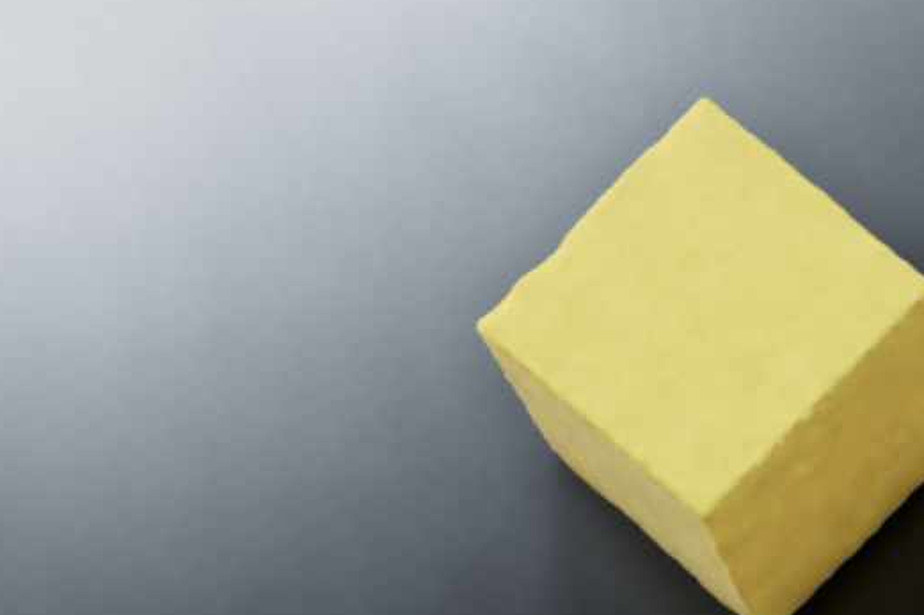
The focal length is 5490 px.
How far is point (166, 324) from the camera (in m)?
0.628
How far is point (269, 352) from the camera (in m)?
0.623
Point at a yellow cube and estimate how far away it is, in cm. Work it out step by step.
Pixel: (846, 388)
Edges: (587, 213), (891, 512)
Size in the image = sqrt((891 - 587)^2 + (512 - 213)^2) = 426 px
Real size: about 4.7 cm
Distance = focal length * real size / size in the image = 5490 * 4.7 / 426 = 60.6 cm
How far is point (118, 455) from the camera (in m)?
0.622
